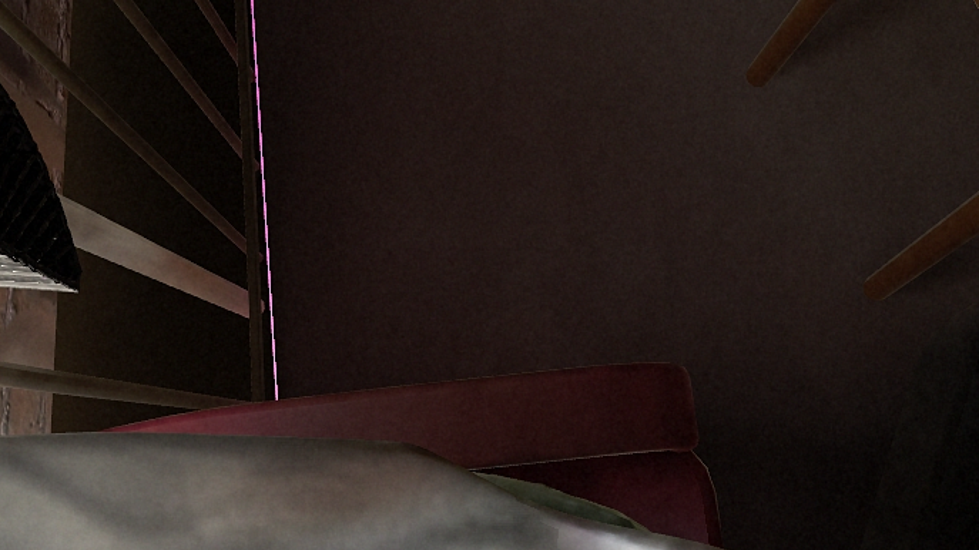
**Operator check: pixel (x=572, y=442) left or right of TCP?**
Right

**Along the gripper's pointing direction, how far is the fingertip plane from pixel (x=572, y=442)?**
~369 millimeters

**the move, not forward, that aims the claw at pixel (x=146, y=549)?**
16 millimeters to the right / 17 millimeters down

